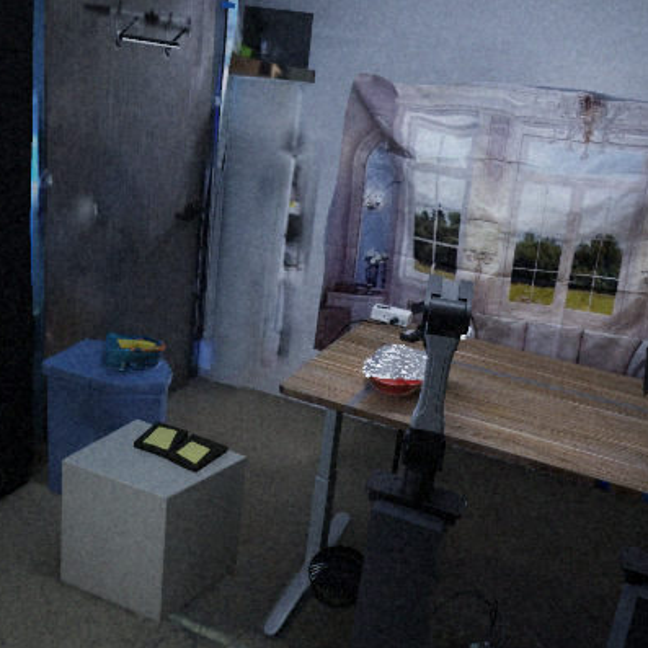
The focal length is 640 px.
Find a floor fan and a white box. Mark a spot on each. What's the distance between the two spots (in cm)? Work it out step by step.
Floor fan: at (341, 575), depth ≈ 210.1 cm
White box: at (167, 510), depth ≈ 182.1 cm
Offset in the image plane ≈ 57.5 cm
Depth offset = 210.1 - 182.1 = 28.0 cm
Distance = sqrt(offset in the image plane^2 + depth offset^2) = sqrt(57.5^2 + 28.0^2) = 64.0 cm
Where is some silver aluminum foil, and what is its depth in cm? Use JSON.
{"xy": [394, 364], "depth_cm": 170.4}
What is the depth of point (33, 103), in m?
2.132
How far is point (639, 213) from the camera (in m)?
1.994
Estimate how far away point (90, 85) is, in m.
2.376
